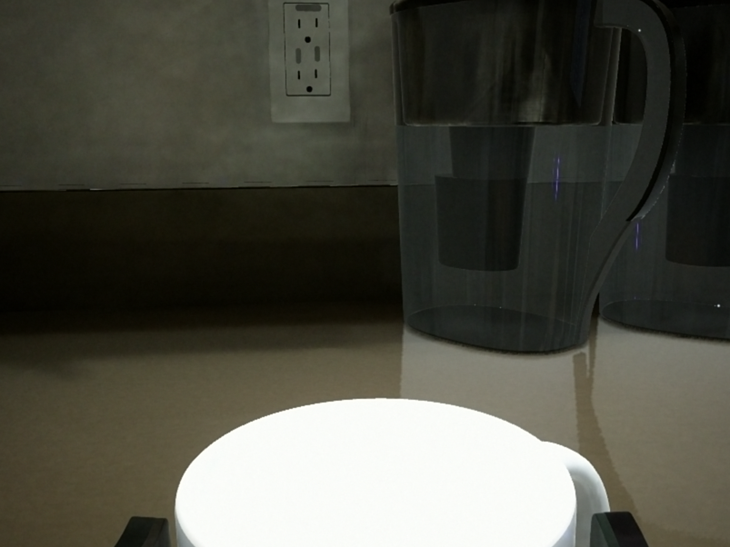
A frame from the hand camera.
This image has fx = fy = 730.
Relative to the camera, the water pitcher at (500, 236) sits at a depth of 50.9cm.
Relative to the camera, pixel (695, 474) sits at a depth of 34.7cm.
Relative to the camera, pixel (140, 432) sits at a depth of 40.6cm.
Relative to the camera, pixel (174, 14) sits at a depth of 62.8cm.
